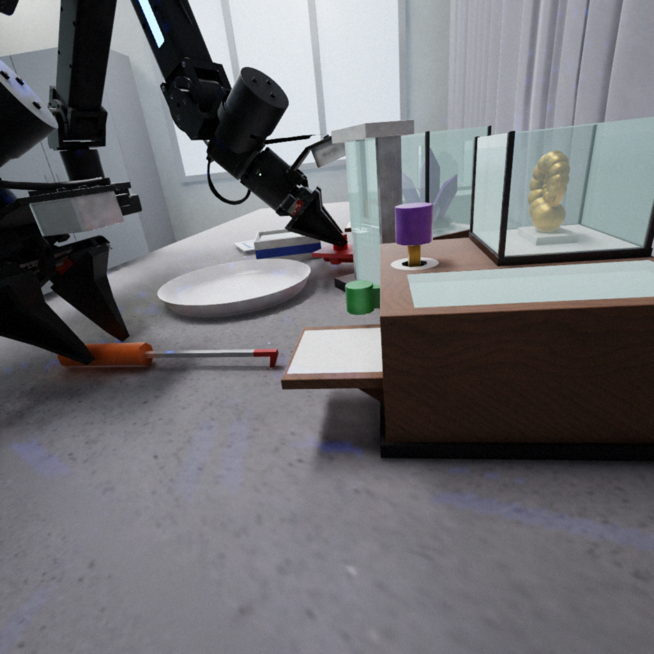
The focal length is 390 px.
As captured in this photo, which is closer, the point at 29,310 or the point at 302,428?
the point at 302,428

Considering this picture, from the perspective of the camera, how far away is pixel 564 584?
0.455 feet

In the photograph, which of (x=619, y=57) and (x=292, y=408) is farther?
(x=619, y=57)

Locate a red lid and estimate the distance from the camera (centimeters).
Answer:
(329, 251), 52.9 centimeters

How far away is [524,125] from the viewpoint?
77.9 centimetres

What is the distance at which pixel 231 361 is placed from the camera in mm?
324

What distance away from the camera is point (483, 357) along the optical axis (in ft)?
0.577

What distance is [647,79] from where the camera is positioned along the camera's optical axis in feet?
1.165

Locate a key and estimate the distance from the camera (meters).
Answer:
(408, 217), 0.227 meters

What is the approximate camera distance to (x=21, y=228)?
11.48 inches

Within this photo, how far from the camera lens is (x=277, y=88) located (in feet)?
1.473

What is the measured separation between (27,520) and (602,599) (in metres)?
0.249

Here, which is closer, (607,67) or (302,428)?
(302,428)

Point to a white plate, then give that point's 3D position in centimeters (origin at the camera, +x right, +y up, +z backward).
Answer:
(249, 289), at (-10.0, 4.8, -49.7)

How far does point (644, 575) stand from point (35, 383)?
0.404 m

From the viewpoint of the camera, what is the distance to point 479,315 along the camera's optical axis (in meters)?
0.168

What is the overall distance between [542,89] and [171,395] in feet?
2.568

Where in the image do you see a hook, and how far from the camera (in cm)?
[143, 358], 32.4 cm

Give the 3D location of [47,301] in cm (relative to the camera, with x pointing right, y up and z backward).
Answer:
(-39.9, 3.6, -55.1)

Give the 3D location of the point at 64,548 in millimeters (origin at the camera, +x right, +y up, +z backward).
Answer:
(-117, -99, -173)

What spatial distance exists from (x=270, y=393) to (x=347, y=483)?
0.101 metres
